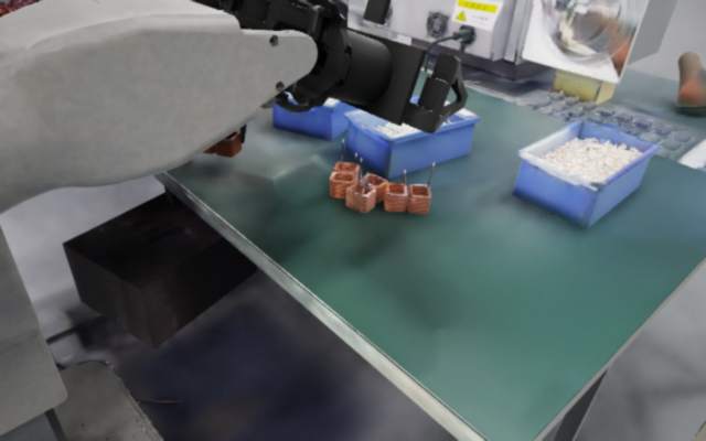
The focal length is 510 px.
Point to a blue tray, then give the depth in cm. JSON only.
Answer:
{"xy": [533, 184], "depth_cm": 60.3}

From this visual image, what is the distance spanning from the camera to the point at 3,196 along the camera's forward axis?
0.839 ft

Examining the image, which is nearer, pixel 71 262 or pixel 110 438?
pixel 110 438

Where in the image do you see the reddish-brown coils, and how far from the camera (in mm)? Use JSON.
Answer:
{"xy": [355, 195], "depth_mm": 573}

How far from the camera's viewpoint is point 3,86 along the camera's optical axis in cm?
23.8

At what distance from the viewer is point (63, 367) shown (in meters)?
1.251

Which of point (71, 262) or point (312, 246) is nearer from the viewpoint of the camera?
point (312, 246)

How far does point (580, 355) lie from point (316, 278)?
23.8cm

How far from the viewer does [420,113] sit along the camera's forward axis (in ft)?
1.443

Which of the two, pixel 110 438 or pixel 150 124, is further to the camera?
pixel 110 438

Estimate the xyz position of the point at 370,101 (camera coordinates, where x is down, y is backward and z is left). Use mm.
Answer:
(-105, -448, -15)

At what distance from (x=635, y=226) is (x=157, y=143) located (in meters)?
0.534

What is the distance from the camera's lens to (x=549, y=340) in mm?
429

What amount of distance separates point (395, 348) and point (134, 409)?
2.237 feet

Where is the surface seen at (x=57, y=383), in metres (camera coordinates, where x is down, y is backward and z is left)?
(0.184, -0.570, 0.333)

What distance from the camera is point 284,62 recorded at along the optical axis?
330mm

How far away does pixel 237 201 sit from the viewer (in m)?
0.586

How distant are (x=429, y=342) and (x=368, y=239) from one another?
15.0 cm

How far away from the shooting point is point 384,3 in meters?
0.422
